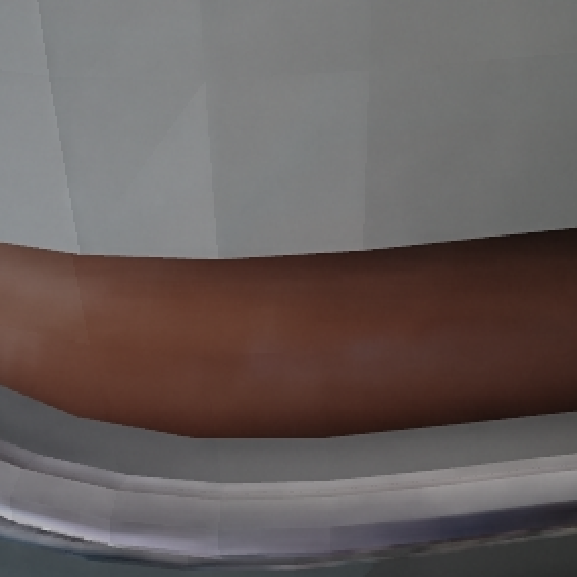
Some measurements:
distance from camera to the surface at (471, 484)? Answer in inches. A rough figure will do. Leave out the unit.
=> 3
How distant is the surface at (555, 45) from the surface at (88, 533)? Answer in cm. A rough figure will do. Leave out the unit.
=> 4
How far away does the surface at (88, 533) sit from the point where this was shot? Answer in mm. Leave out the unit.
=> 73
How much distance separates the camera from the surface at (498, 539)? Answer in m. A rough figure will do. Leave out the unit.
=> 0.07
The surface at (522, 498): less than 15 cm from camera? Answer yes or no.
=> Yes.
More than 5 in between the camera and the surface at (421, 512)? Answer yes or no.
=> No.
